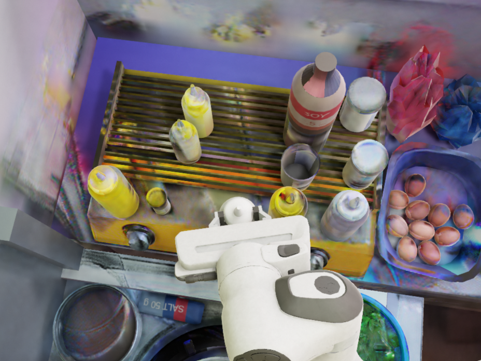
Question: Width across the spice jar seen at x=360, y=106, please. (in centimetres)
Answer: 6.7 cm.

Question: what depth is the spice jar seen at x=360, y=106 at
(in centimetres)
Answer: 105.0 cm.

